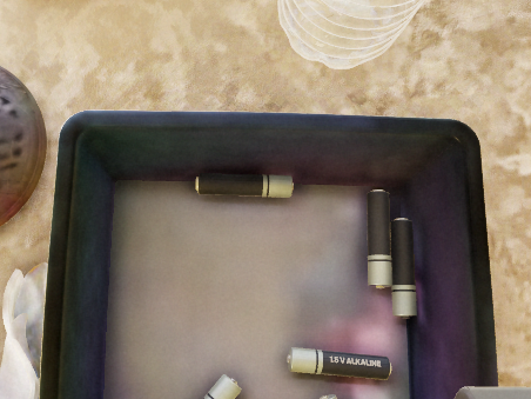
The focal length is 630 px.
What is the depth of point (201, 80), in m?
0.31
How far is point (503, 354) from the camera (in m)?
0.29
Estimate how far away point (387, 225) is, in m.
0.28
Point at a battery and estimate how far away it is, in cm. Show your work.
Pixel: (400, 301)
Edge pixels: (400, 217), (405, 318)
Apparent size = sqrt((405 - 400)**2 + (318 - 217)**2) = 101 px
Real size ~ 4.5 cm
Depth = focal length * real size / apparent size = 630 * 4.5 / 101 = 28.1 cm
